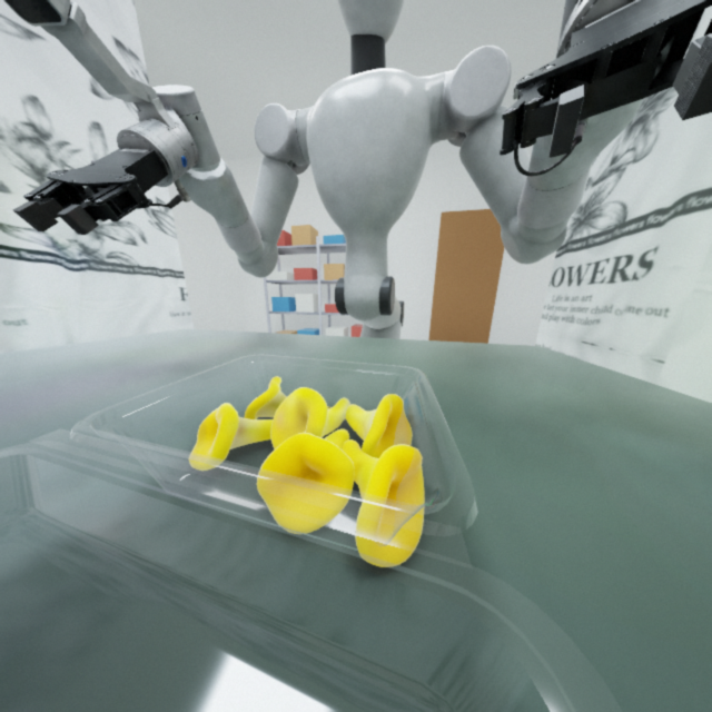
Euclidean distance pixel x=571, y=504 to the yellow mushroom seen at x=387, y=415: 9.6 centimetres
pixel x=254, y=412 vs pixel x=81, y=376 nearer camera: Pixel x=254, y=412
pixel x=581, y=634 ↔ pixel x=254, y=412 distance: 16.9 centimetres
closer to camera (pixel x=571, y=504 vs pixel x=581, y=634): Pixel x=581, y=634
